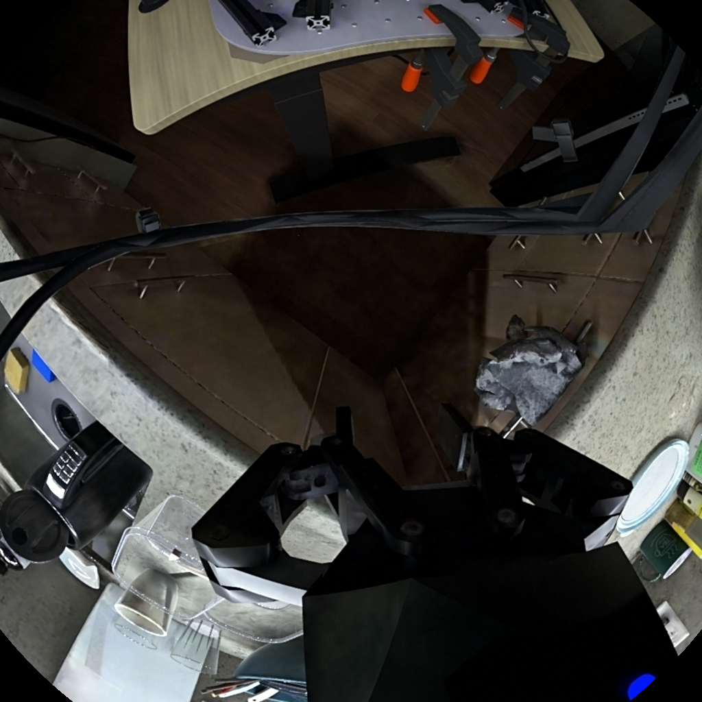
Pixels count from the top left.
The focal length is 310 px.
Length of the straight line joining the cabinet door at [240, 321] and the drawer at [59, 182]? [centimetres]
72.5 cm
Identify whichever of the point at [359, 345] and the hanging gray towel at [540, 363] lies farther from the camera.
The point at [359, 345]
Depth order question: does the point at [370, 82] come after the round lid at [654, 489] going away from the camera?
Yep
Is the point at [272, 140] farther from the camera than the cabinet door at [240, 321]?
Yep
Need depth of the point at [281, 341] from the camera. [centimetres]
73.7 cm
